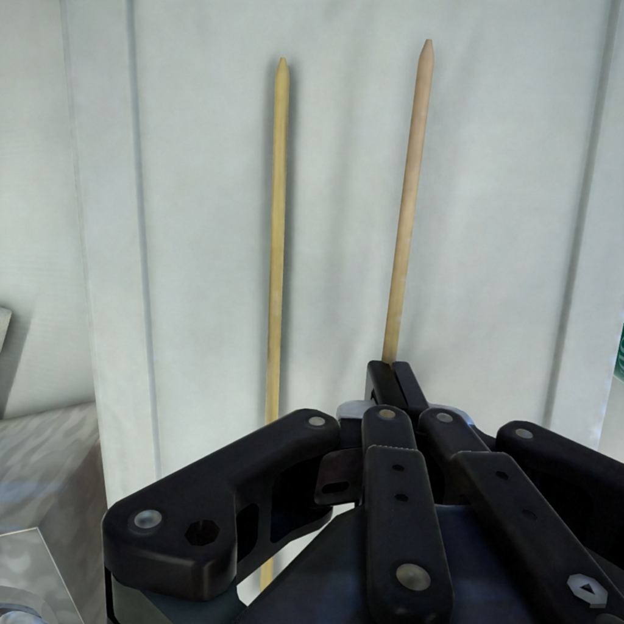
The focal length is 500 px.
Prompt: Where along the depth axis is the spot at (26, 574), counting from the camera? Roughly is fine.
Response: 23 centimetres.

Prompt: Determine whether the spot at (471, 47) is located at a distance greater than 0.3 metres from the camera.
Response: No.

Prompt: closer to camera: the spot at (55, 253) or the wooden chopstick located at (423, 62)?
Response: The wooden chopstick located at (423, 62).

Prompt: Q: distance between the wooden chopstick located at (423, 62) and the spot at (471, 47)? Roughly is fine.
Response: 4 centimetres.

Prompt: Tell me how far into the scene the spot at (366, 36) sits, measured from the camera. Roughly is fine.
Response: 16 centimetres.

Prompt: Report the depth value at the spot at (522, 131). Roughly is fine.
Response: 17 centimetres.

